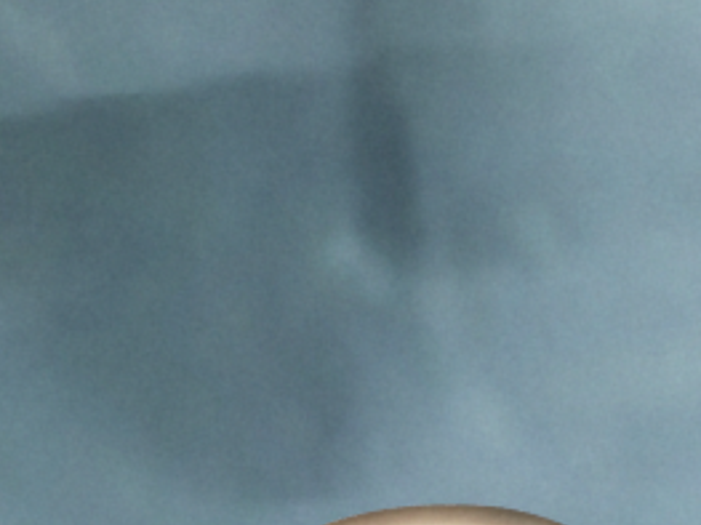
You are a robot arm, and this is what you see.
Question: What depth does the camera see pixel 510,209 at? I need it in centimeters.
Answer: Approx. 18.2 cm

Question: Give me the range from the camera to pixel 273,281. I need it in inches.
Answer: Approx. 7.3 in

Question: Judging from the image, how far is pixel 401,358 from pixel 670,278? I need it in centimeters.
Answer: Approx. 2.6 cm

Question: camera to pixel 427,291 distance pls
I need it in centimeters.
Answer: Approx. 18.5 cm

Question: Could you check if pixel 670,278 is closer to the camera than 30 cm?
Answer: Yes

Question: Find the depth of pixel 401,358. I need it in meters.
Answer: Approx. 0.187 m

